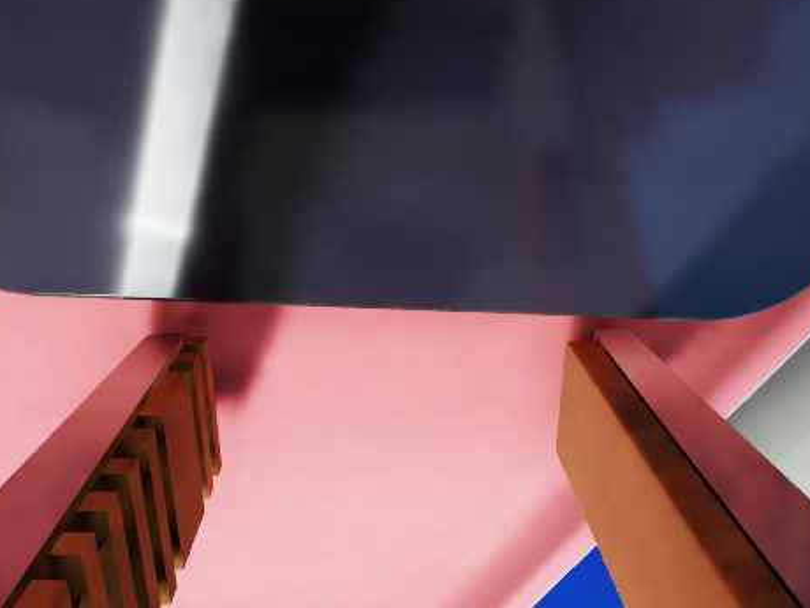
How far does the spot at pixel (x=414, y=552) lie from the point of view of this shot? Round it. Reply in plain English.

The depth is 10 cm.

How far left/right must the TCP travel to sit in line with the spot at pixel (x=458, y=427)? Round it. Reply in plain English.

Maybe 1 cm to the right.

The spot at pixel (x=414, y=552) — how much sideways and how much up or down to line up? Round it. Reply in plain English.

0 cm to the right and 3 cm down, then it's aligned.

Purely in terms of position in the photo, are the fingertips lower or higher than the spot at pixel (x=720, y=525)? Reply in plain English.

The fingertips are higher in the photo.

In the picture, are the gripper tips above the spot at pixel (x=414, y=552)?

Yes.

